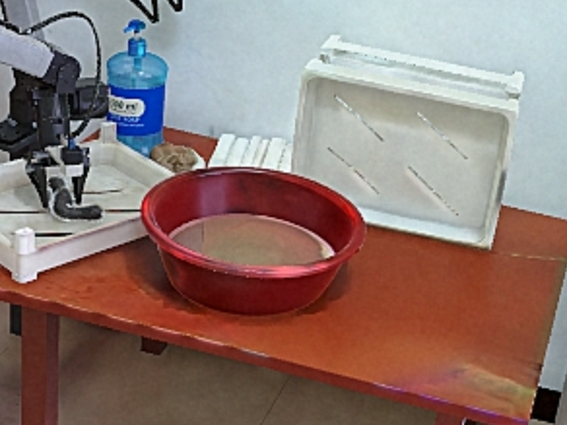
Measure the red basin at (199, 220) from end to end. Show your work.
Physical size ≈ 33.2 cm
Edge pixels: (155, 241), (362, 241)
Apparent size = 362 - 155 = 207 px
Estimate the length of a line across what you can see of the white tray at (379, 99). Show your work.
Physical size ≈ 40.1 cm
Edge pixels: (295, 133), (506, 176)
Apparent size = √((506 - 295)² + (176 - 133)²) = 215 px
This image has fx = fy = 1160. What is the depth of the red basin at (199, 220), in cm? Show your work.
Depth = focal length × physical size / apparent size = 1160 × 33.2 / 207 = 186.0 cm
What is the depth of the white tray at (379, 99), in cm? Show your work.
Depth = focal length × physical size / apparent size = 1160 × 40.1 / 215 = 216.4 cm
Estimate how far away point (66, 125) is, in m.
2.041
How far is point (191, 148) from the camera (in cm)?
240.6
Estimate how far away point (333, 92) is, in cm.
216.0
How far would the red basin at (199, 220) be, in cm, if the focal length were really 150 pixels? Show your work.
Depth = focal length × physical size / apparent size = 150 × 33.2 / 207 = 24.1 cm
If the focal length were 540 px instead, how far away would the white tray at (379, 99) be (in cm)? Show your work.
Depth = focal length × physical size / apparent size = 540 × 40.1 / 215 = 100.7 cm
